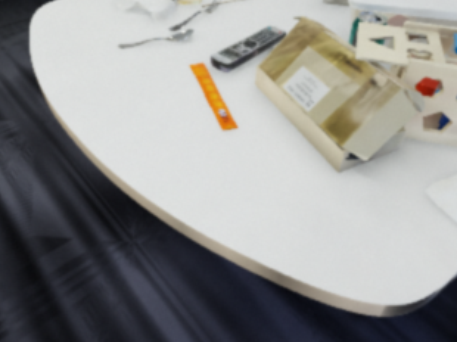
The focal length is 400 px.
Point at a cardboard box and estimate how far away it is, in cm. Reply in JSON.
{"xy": [348, 89], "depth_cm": 61.2}
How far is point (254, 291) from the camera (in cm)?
125.3
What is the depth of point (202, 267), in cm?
131.0
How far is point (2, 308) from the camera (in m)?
1.19
